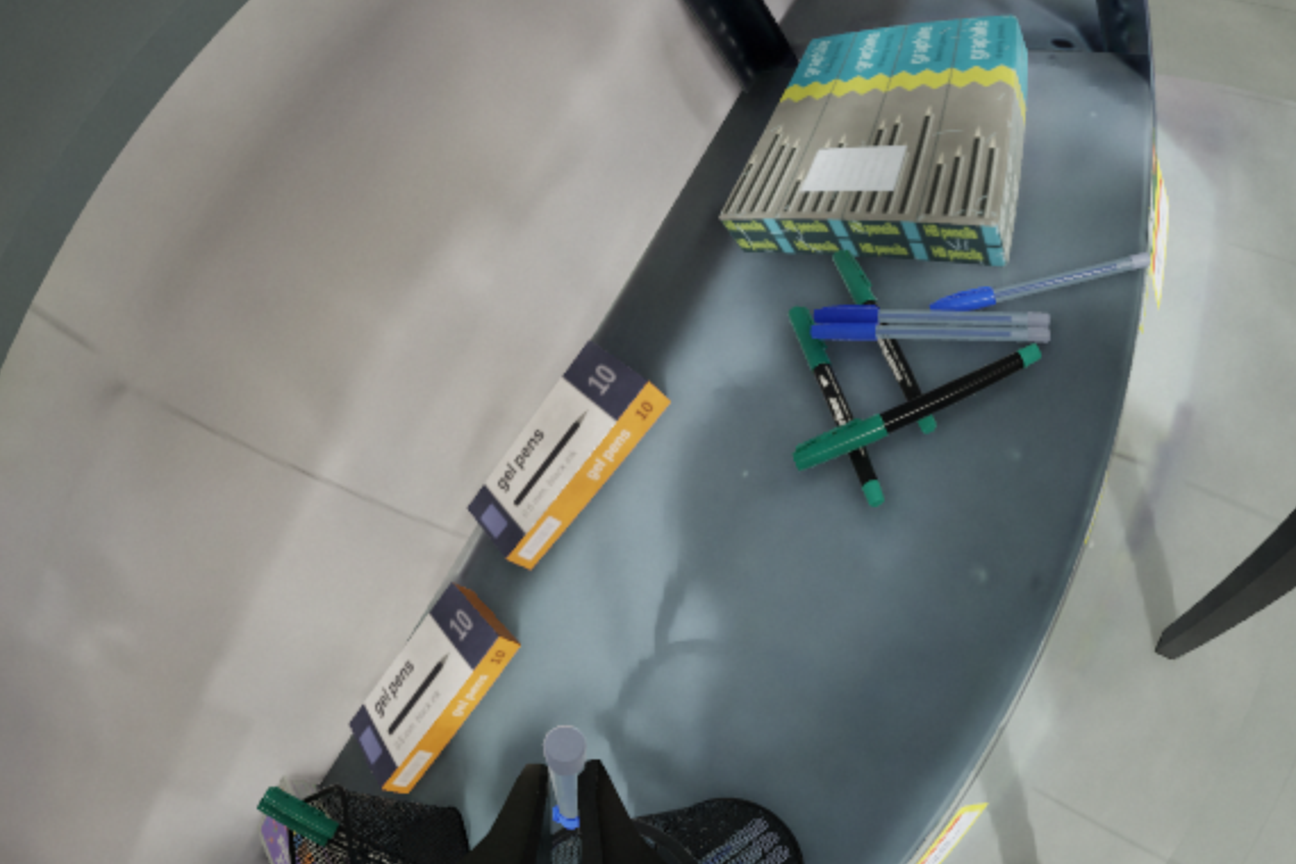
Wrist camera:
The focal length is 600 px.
Input: quick check: the blue pen @ (558,751) or the pencil box pack @ (903,148) closer to cam?
Output: the blue pen
Input: What's the spatial distance between the blue pen @ (558,751) and the orange white pen box @ (599,435)? Report lengths in mm.
Output: 307 millimetres
Input: Of the black mesh pen holder @ (451,824) and the green-capped black pen @ (912,414), which one is farther from the camera?
Output: the black mesh pen holder
